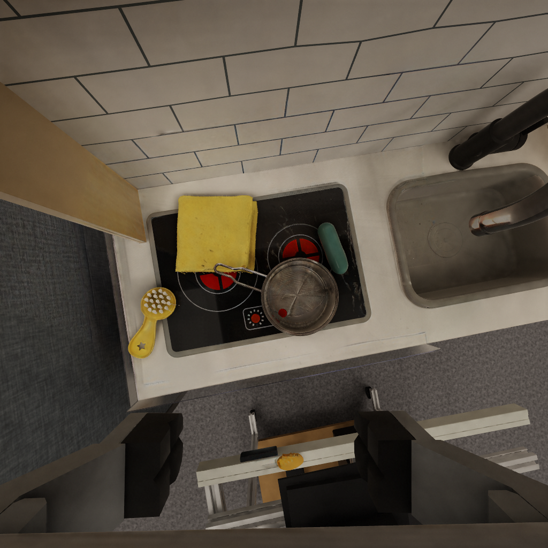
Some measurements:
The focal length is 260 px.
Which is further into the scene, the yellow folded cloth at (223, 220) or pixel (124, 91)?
yellow folded cloth at (223, 220)
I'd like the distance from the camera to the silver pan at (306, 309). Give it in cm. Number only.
35.1
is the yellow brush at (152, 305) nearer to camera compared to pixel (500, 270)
Yes
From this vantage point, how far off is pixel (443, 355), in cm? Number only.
101.4
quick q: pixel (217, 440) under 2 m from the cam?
Yes
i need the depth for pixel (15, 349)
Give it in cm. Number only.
27.4
